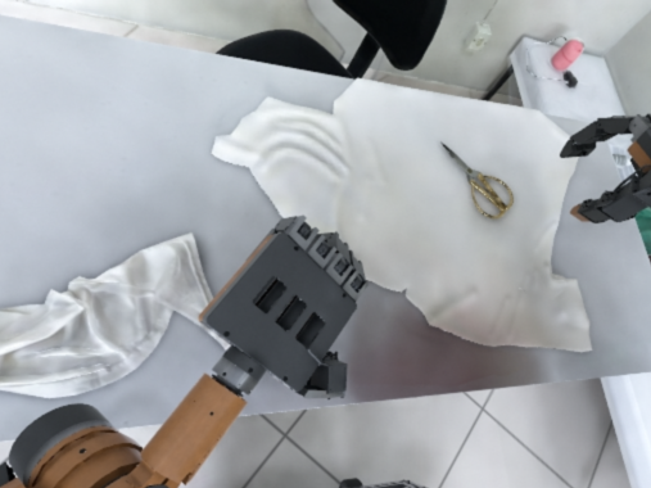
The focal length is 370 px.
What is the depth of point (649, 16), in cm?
150.6
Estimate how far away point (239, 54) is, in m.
0.983
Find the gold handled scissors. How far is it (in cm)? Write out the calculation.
Position in the image: (461, 162)
Endpoints: (448, 152), (505, 210)
Apparent size = √((505 − 448)² + (210 − 152)²) = 81 px
Actual size ≈ 15.9 cm
Distance from the camera = focal length × actual size ÷ apparent size = 370 × 15.9 ÷ 81 = 72.6 cm
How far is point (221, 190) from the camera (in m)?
0.575
